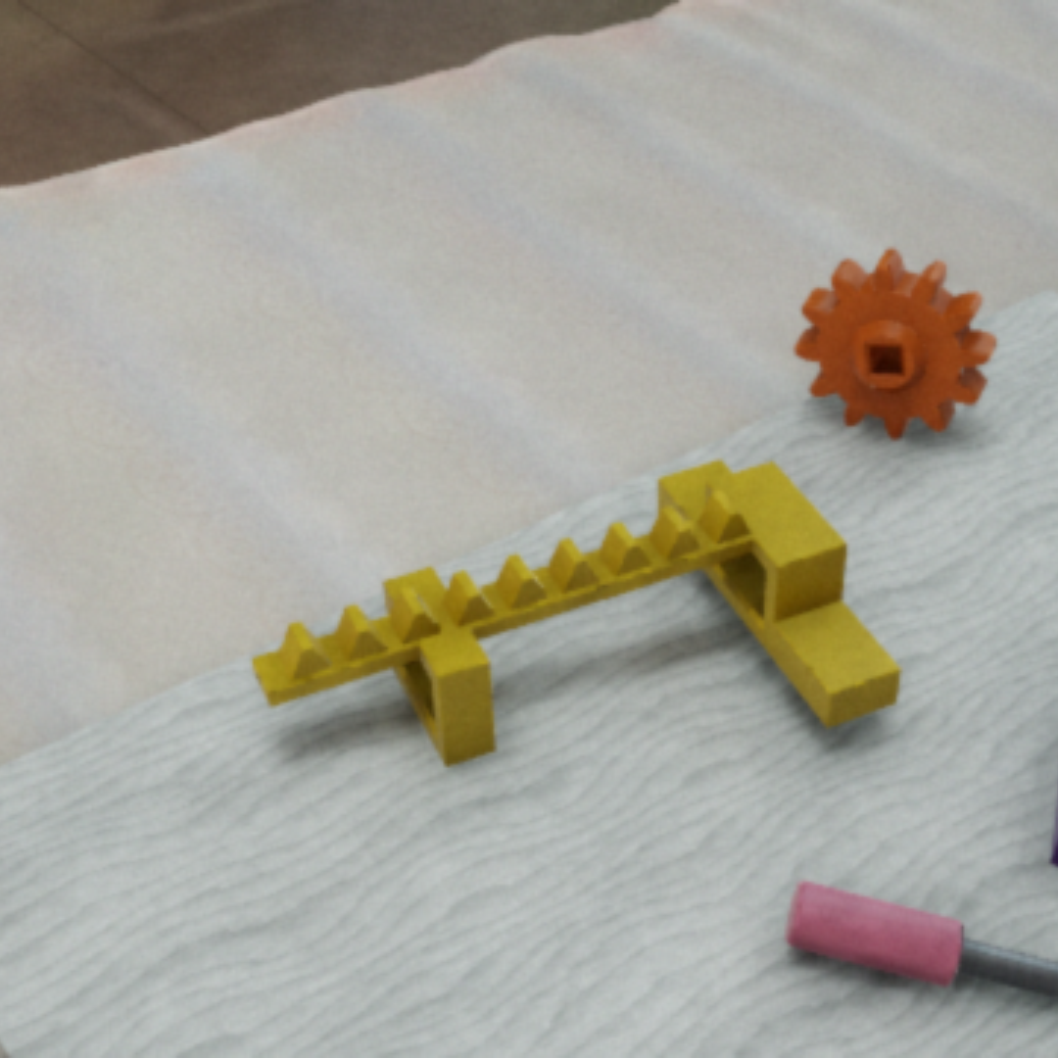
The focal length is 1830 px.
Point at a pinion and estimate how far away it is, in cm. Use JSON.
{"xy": [889, 333], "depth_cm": 49.2}
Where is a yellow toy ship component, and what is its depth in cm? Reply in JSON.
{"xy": [827, 659], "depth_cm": 40.7}
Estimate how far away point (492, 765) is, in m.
0.404
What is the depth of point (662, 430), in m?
0.520
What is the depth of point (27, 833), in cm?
38.1
